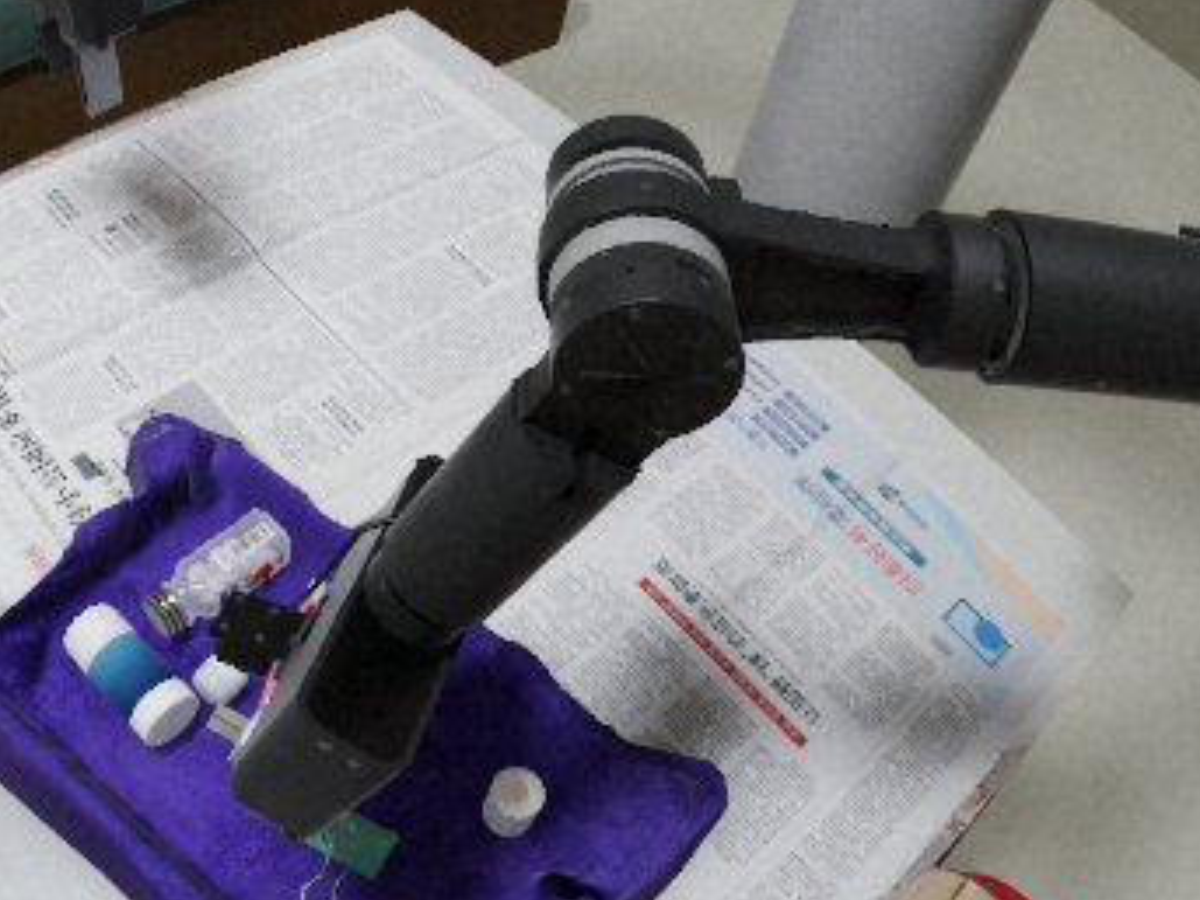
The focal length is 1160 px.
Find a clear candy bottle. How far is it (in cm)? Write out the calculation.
Position in the image: (232, 551)
Edges: (178, 601), (281, 529)
Size in pixels = √((281 − 178)² + (601 − 529)²) = 126 px
True size ≈ 7.1 cm
Depth = focal length × true size ÷ size in pixels = 1160 × 7.1 ÷ 126 = 65.4 cm
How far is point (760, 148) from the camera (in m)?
0.868
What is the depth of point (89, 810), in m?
0.543
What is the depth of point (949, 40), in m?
0.695
